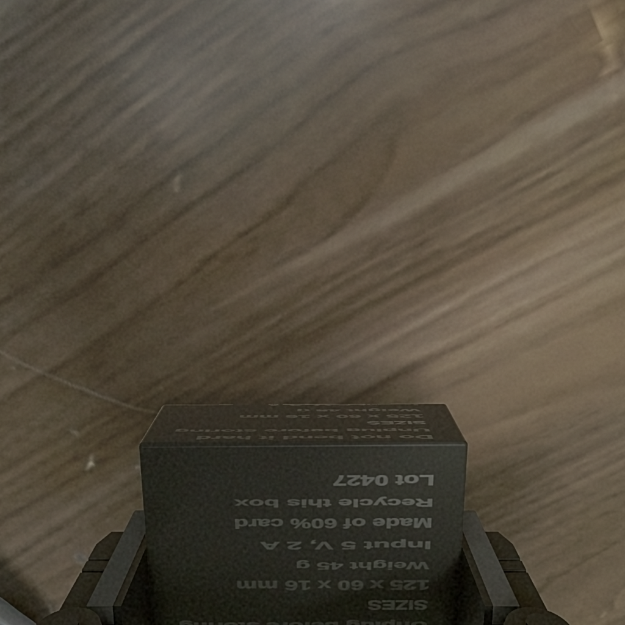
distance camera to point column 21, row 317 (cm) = 19.9
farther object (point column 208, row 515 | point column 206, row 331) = point column 206, row 331
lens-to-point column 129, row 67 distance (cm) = 17.7
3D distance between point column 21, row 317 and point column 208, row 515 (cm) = 10.3
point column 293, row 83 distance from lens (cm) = 17.8
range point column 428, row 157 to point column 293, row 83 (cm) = 4.4
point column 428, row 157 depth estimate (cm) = 18.4
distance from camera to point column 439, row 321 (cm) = 20.0
